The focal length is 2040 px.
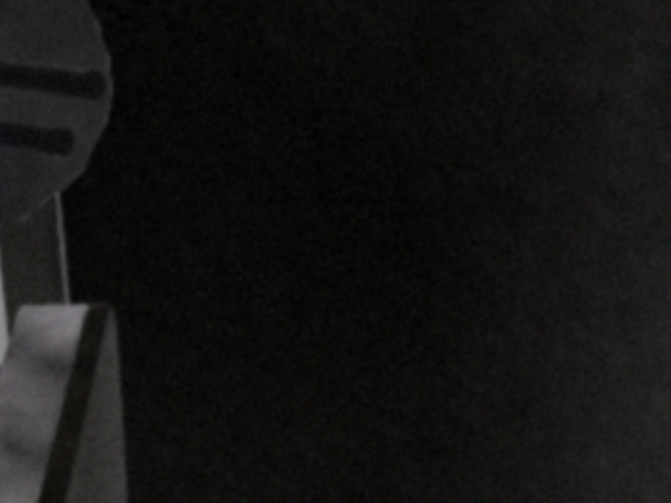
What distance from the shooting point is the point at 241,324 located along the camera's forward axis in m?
1.35

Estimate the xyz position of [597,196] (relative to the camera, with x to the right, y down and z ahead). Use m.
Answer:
(0.172, -0.036, 1.340)

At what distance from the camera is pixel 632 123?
1317 mm

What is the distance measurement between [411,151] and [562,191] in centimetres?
10.7

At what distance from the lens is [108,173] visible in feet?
4.20

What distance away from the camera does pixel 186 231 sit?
1307 millimetres

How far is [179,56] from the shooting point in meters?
1.25

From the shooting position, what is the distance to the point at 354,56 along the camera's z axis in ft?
4.15

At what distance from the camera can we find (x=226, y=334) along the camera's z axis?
134.8 cm

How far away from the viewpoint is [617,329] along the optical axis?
139.3 cm

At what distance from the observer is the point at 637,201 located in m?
1.35

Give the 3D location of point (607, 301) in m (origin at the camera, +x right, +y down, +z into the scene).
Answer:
(0.184, 0.034, 1.381)

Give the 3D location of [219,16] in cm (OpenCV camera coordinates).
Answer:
(-7.0, -14.3, 123.8)
